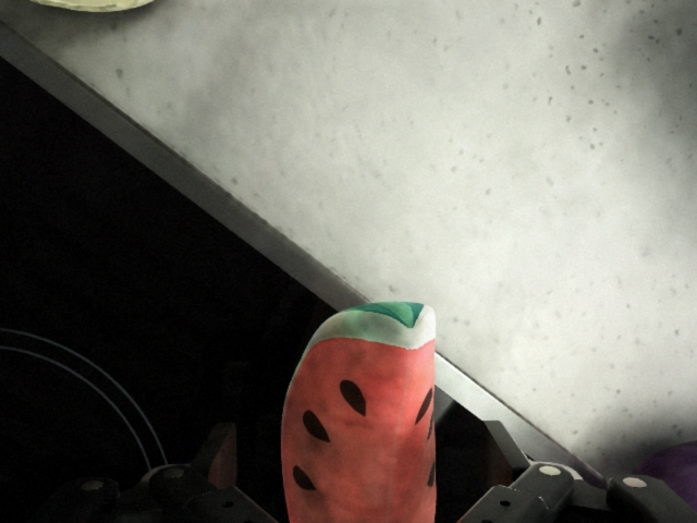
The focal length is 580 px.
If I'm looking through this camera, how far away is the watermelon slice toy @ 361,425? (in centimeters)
16.3 cm
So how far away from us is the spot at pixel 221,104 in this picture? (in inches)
8.4 in
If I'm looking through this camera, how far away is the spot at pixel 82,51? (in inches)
8.3 in
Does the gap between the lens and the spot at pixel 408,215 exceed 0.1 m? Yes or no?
yes
